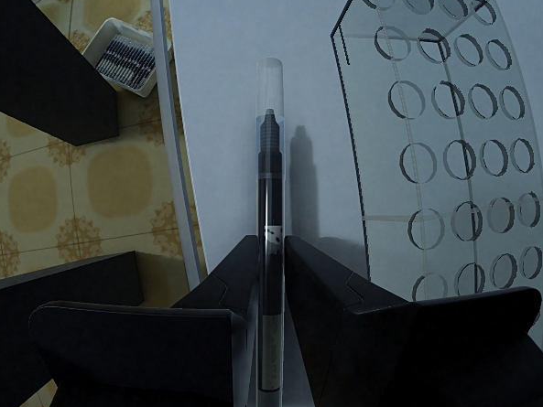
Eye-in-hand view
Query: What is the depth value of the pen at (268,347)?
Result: 0.104 metres
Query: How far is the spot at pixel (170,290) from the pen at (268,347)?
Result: 0.801 metres
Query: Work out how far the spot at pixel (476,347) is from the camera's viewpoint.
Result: 0.041 metres
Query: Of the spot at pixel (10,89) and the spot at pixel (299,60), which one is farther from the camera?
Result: the spot at pixel (10,89)
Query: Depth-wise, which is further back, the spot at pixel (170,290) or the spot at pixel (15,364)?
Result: the spot at pixel (170,290)
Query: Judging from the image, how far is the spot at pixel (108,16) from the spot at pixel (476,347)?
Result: 1.165 metres
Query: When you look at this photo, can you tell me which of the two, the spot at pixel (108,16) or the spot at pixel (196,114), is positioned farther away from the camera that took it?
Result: the spot at pixel (108,16)
